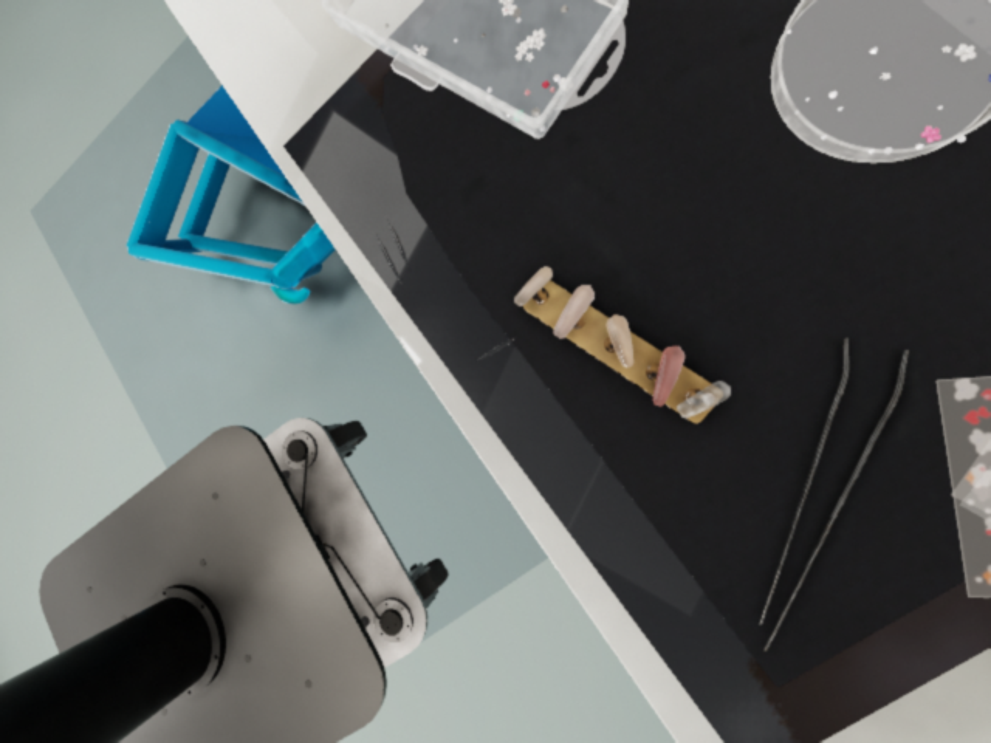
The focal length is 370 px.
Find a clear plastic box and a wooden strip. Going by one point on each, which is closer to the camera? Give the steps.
Clear plastic box: at (468, 58), depth ≈ 23.0 cm
Wooden strip: at (581, 327), depth ≈ 20.5 cm
Depths: 20.5 < 23.0
Answer: wooden strip
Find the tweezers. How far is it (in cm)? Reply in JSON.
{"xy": [897, 395], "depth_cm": 17.4}
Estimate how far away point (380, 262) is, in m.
0.239
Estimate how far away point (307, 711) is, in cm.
62.6
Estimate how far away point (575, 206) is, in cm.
21.4
